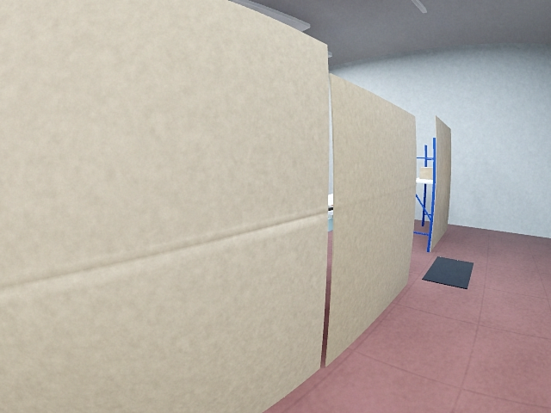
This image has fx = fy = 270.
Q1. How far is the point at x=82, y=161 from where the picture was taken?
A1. It's roughly 400 millimetres from the lens.

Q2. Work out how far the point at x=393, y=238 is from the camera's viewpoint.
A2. 1500 millimetres or so.

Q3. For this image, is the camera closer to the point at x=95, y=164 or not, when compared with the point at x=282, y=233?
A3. Yes

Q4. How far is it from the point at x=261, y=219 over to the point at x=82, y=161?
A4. Roughly 486 millimetres.

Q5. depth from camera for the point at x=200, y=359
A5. Approximately 631 millimetres.

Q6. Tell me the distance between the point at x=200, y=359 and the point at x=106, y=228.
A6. About 436 millimetres, straight-line.

